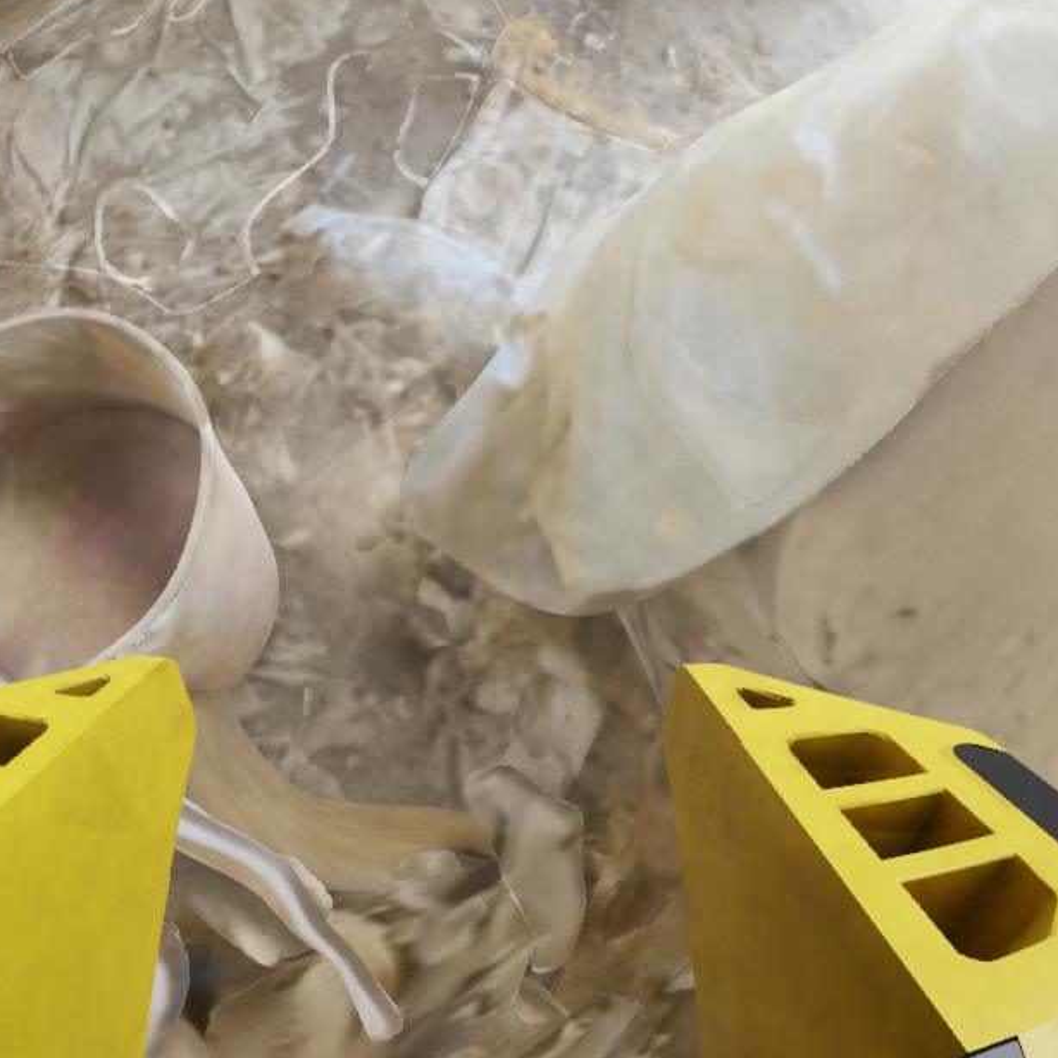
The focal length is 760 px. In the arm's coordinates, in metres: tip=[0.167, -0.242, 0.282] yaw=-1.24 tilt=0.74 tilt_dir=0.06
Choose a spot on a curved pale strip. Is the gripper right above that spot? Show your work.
Curved pale strip: at (221, 846)
Spot straight below the gripper: (322, 624)
Error right in the image ≈ -0.039 m
Error up in the image ≈ -0.065 m
Image right, in the arm's axes = (cos(yaw), sin(yaw)) = (cos(-1.24), sin(-1.24)) = (0.325, -0.946)
Image up, in the arm's axes = (-sin(yaw), cos(yaw)) = (0.946, 0.325)
Move = error right * image right + error up * image up = -0.039 * (0.325, -0.946) + (-0.065) * (0.946, 0.325) = (-0.074, 0.016) m
New position = tip + move = (0.167, -0.242) + (-0.074, 0.016) = (0.093, -0.226) m
Length of the move = sqrt((-0.074)^2 + 0.016^2) = 0.076 m
Lined up (within 0.02 m)? 0.076 >= 0.02, so no
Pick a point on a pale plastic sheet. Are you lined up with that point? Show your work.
Pale plastic sheet: at (781, 273)
Spot straight below the gripper: (322, 624)
Error right in the image ≈ 0.165 m
Error up in the image ≈ 0.141 m
Image right, in the arm's axes = (cos(yaw), sin(yaw)) = (cos(-1.24), sin(-1.24)) = (0.325, -0.946)
Image up, in the arm's axes = (-sin(yaw), cos(yaw)) = (0.946, 0.325)
Move = error right * image right + error up * image up = 0.165 * (0.325, -0.946) + 0.141 * (0.946, 0.325) = (0.187, -0.110) m
New position = tip + move = (0.167, -0.242) + (0.187, -0.110) = (0.354, -0.352) m
Length of the move = sqrt(0.187^2 + (-0.110)^2) = 0.217 m
Lined up (within 0.02 m)? 0.217 >= 0.02, so no
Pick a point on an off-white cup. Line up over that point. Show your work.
Off-white cup: at (68, 529)
Spot straight below the gripper: (322, 624)
Error right in the image ≈ -0.128 m
Error up in the image ≈ 0.041 m
Image right, in the arm's axes = (cos(yaw), sin(yaw)) = (cos(-1.24), sin(-1.24)) = (0.325, -0.946)
Image up, in the arm's axes = (-sin(yaw), cos(yaw)) = (0.946, 0.325)
Move = error right * image right + error up * image up = -0.128 * (0.325, -0.946) + 0.041 * (0.946, 0.325) = (-0.003, 0.134) m
New position = tip + move = (0.167, -0.242) + (-0.003, 0.134) = (0.164, -0.108) m
Length of the move = sqrt((-0.003)^2 + 0.134^2) = 0.134 m
Lined up already (within 0.02 m)? 0.134 >= 0.02, so no
